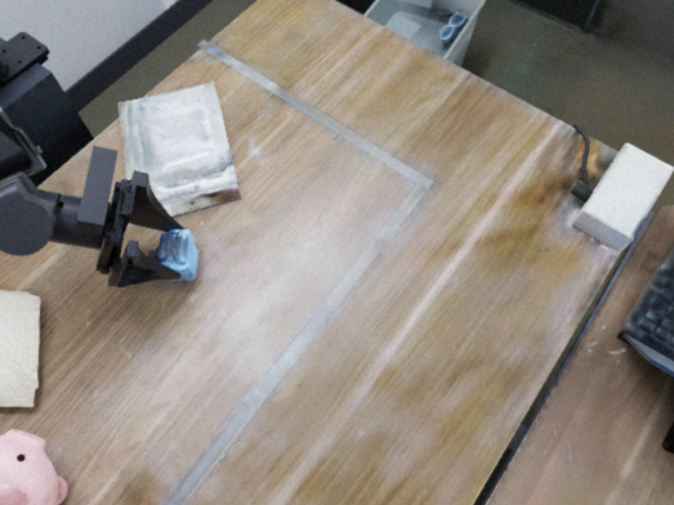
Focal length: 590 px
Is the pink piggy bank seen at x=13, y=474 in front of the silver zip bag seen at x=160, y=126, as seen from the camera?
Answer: yes
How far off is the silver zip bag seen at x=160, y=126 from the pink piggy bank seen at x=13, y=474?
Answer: about 498 mm
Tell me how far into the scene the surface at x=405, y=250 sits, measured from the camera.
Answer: about 810 mm
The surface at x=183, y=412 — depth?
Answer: about 725 mm
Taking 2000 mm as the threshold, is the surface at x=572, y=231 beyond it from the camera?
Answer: no
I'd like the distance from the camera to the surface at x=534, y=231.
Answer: about 818 mm
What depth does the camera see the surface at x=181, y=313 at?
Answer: about 778 mm
